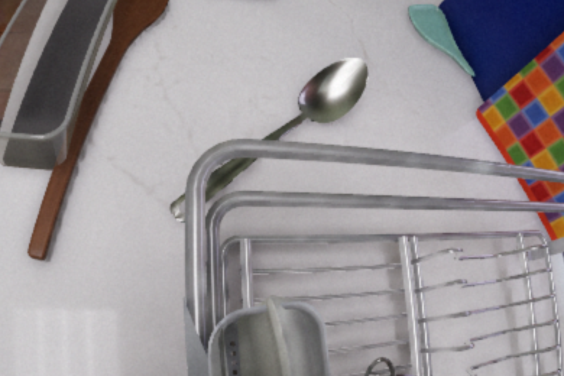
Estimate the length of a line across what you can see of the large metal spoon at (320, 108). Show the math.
Real size ≈ 4.4 cm
Endpoints: (302, 89), (333, 121)
Size in pixels = sqrt((333 - 302)^2 + (121 - 89)^2) = 45 px
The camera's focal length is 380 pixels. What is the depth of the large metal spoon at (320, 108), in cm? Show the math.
Distance from the camera = focal length * real size / size in pixels = 380 * 4.4 / 45 = 37.2 cm
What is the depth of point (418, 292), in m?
0.277
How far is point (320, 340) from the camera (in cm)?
14.0
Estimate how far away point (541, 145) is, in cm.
40.0
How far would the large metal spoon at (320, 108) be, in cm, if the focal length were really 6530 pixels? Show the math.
Distance from the camera = focal length * real size / size in pixels = 6530 * 4.4 / 45 = 638.5 cm
